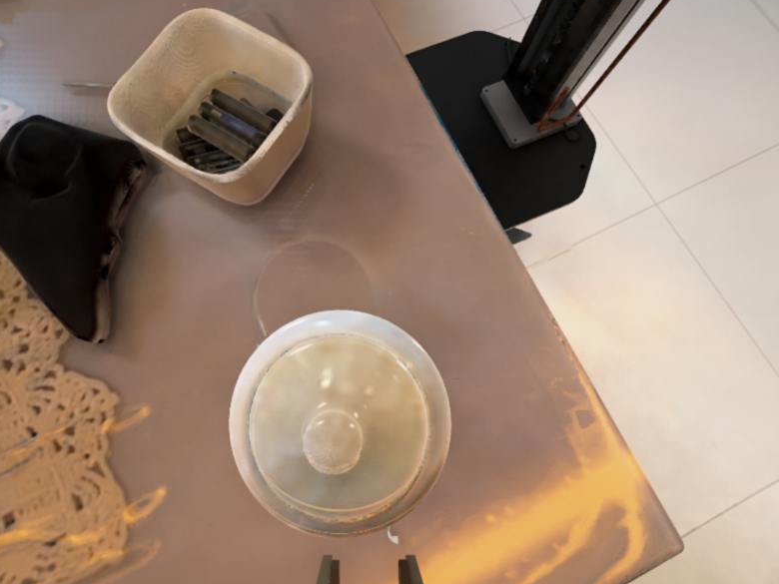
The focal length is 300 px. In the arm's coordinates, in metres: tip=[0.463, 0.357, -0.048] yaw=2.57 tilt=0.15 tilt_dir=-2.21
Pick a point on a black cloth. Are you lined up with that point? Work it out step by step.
Black cloth: pixel (41, 226)
Spot straight below the gripper: (367, 529)
Error right in the image ≈ -0.175 m
Error up in the image ≈ 0.157 m
Image right, in the arm's axes = (cos(yaw), sin(yaw)) = (cos(2.57), sin(2.57)) = (-0.841, 0.541)
Image up, in the arm's axes = (-sin(yaw), cos(yaw)) = (-0.541, -0.841)
Move = error right * image right + error up * image up = -0.175 * (-0.841, 0.541) + 0.157 * (-0.541, -0.841) = (0.062, -0.227) m
Target = tip + move = (0.463, 0.357) + (0.062, -0.227) = (0.525, 0.130) m
Distance to move = sqrt(0.062^2 + (-0.227)^2) = 0.235 m
Lined up (within 0.02 m)? 0.235 >= 0.02, so no
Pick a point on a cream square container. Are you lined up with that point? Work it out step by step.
Cream square container: pixel (193, 63)
Spot straight below the gripper: (367, 529)
Error right in the image ≈ -0.102 m
Error up in the image ≈ 0.259 m
Image right, in the arm's axes = (cos(yaw), sin(yaw)) = (cos(2.57), sin(2.57)) = (-0.841, 0.541)
Image up, in the arm's axes = (-sin(yaw), cos(yaw)) = (-0.541, -0.841)
Move = error right * image right + error up * image up = -0.102 * (-0.841, 0.541) + 0.259 * (-0.541, -0.841) = (-0.054, -0.273) m
Target = tip + move = (0.463, 0.357) + (-0.054, -0.273) = (0.409, 0.084) m
Distance to move = sqrt((-0.054)^2 + (-0.273)^2) = 0.278 m
Lined up (within 0.02 m)? 0.278 >= 0.02, so no
